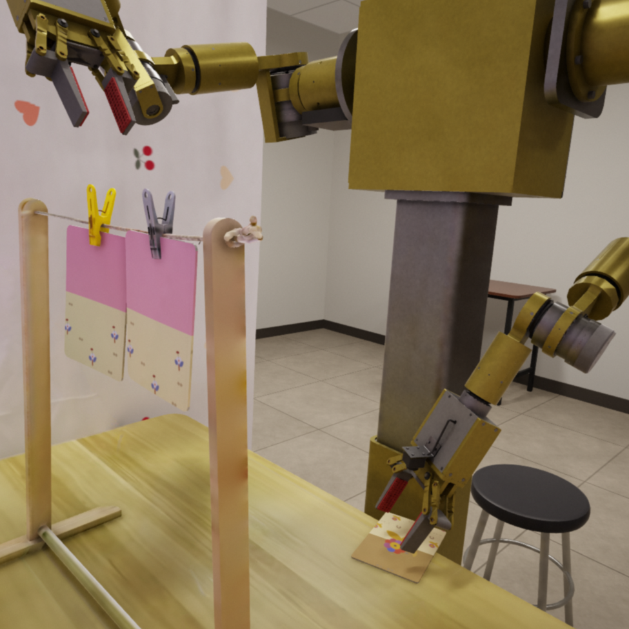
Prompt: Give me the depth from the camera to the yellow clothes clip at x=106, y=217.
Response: Roughly 49.7 centimeters.

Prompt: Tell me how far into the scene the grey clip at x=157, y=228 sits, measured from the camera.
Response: 42.1 centimeters.

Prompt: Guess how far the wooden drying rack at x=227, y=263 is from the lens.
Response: Its depth is about 36.6 centimeters.

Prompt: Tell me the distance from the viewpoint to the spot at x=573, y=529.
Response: 138.9 centimeters, roughly.

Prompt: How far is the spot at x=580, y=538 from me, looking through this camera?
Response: Around 208.1 centimeters.

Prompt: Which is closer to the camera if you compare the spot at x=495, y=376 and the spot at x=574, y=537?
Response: The spot at x=495, y=376 is closest.

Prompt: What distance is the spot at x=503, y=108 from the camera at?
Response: About 70.2 centimeters.

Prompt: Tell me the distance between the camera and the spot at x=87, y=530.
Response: Depth: 76.9 centimeters.

